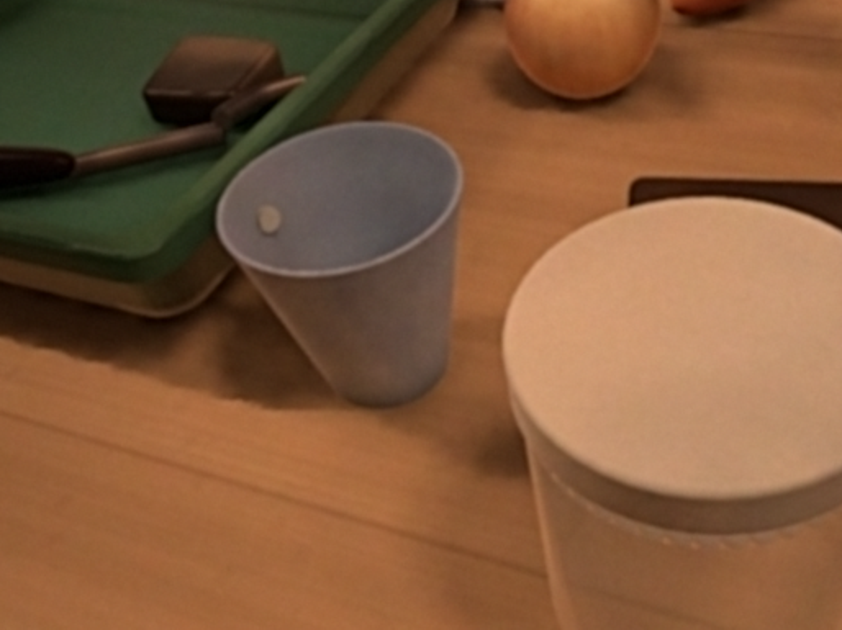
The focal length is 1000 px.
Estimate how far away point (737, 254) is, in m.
0.22
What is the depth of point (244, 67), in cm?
46.4
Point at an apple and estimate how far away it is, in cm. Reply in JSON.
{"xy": [554, 20], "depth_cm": 41.8}
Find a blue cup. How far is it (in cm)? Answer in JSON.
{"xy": [336, 238], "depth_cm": 33.9}
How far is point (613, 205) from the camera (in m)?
0.40
